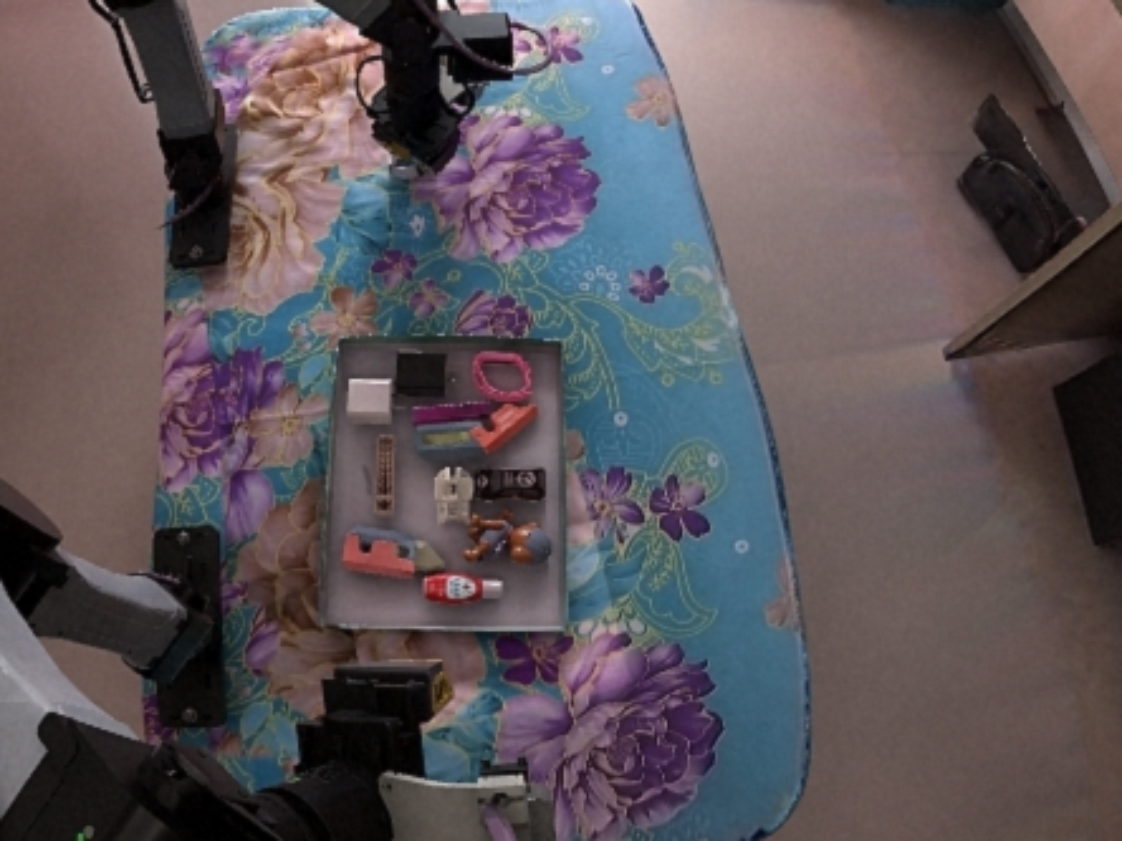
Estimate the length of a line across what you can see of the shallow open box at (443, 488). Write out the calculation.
Physical span ≈ 30.4 cm
Edge pixels: (443, 334), (443, 631)
Span in the image = 631 − 334 = 297 px
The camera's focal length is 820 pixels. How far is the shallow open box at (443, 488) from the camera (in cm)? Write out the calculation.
Depth = focal length × physical span ÷ span in the image = 820 × 30.4 ÷ 297 = 83.9 cm
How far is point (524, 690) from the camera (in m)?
0.765
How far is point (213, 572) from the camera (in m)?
0.763
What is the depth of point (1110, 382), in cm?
118.8
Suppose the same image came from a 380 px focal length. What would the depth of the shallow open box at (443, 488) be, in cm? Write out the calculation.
Depth = focal length × physical span ÷ span in the image = 380 × 30.4 ÷ 297 = 38.9 cm
